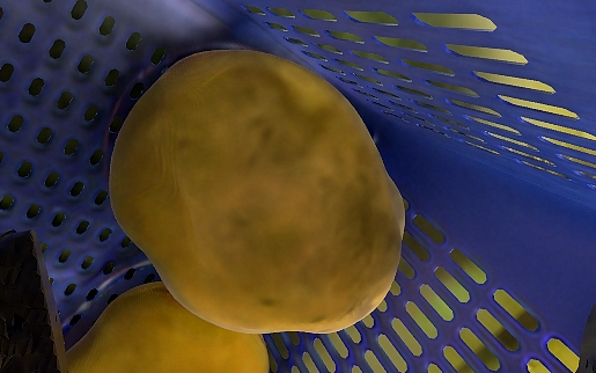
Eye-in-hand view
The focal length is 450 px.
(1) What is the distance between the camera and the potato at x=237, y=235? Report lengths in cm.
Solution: 8.9
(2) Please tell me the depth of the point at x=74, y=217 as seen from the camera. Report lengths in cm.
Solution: 14.1
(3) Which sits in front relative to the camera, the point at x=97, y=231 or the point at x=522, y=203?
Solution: point at x=522, y=203
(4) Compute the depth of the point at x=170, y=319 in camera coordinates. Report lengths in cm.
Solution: 13.1
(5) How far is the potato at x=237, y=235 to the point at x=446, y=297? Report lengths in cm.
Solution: 7.5
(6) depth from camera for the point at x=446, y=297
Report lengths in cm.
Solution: 13.4
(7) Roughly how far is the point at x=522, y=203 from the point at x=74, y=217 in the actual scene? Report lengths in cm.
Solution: 13.1
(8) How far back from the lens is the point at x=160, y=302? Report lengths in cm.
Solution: 13.6
